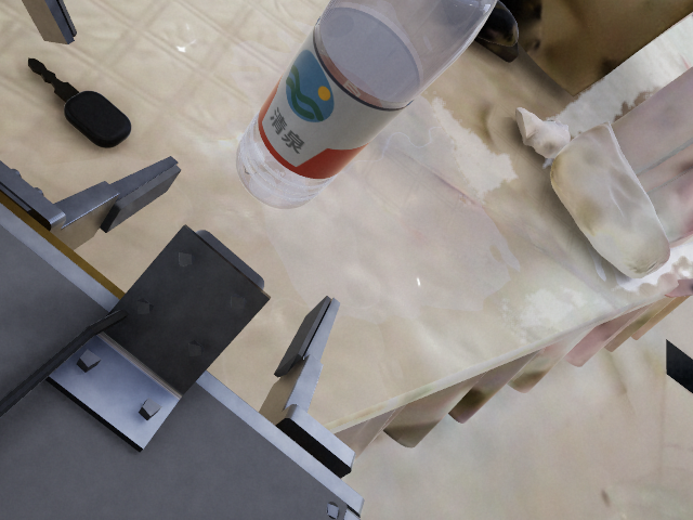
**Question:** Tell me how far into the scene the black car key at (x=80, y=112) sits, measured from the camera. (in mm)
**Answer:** 298 mm.

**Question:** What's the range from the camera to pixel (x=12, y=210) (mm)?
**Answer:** 141 mm.

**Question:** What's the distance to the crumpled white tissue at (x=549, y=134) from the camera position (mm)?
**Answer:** 515 mm.

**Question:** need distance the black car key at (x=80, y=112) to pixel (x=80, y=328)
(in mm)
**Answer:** 215 mm.

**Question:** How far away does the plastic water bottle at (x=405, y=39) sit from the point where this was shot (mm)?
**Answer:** 218 mm.

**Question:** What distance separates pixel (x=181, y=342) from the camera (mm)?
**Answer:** 130 mm.

